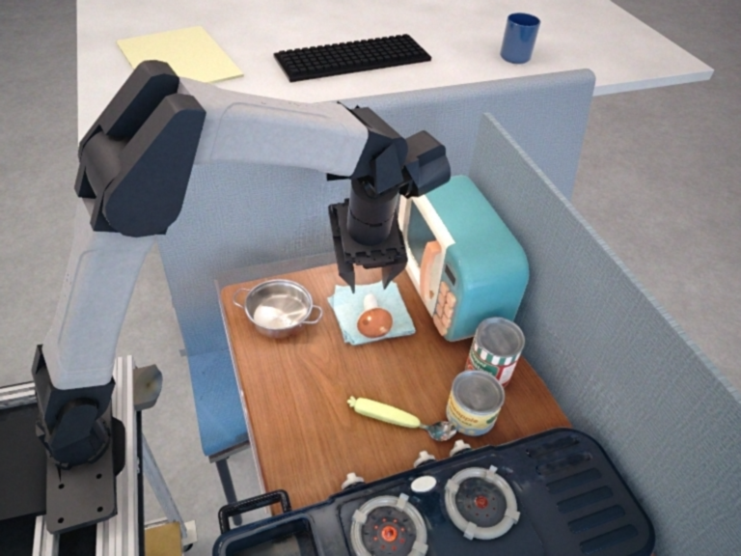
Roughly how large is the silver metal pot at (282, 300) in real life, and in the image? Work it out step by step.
Real span ~ 9.7 cm
Edges: (252, 326), (302, 286)
Span in the image = sqrt((302 - 252)**2 + (326 - 286)**2) = 64 px
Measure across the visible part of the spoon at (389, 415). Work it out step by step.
Real span ~ 14.0 cm
Edges: (350, 405), (454, 433)
Span in the image = sqrt((454 - 350)**2 + (433 - 405)**2) = 108 px
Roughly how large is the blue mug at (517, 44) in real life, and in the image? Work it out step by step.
Real span ~ 12.2 cm
Edges: (513, 63), (525, 13)
Span in the image = sqrt((525 - 513)**2 + (63 - 13)**2) = 51 px
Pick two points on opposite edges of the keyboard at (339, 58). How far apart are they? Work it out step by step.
Real span ~ 35.5 cm
Edges: (279, 67), (422, 48)
Span in the image = sqrt((422 - 279)**2 + (67 - 48)**2) = 144 px
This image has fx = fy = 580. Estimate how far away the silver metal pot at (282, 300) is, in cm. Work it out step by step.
Distance from the camera = focal length * real span / span in the image = 580 * 9.7 / 64 = 87.9 cm
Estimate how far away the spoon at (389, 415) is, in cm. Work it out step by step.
Distance from the camera = focal length * real span / span in the image = 580 * 14.0 / 108 = 75.2 cm
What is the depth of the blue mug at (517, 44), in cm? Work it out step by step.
Distance from the camera = focal length * real span / span in the image = 580 * 12.2 / 51 = 138.7 cm
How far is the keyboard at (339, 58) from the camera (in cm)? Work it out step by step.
Distance from the camera = focal length * real span / span in the image = 580 * 35.5 / 144 = 143.0 cm
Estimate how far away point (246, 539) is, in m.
0.620
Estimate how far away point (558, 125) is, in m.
1.054
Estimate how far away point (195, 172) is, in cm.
87.9
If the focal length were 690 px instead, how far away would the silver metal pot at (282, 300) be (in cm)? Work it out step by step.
Distance from the camera = focal length * real span / span in the image = 690 * 9.7 / 64 = 104.6 cm
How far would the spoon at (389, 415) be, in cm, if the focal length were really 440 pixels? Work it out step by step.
Distance from the camera = focal length * real span / span in the image = 440 * 14.0 / 108 = 57.0 cm
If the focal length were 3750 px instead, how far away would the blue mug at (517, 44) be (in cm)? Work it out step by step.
Distance from the camera = focal length * real span / span in the image = 3750 * 12.2 / 51 = 897.1 cm
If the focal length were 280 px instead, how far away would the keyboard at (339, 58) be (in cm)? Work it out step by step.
Distance from the camera = focal length * real span / span in the image = 280 * 35.5 / 144 = 69.0 cm
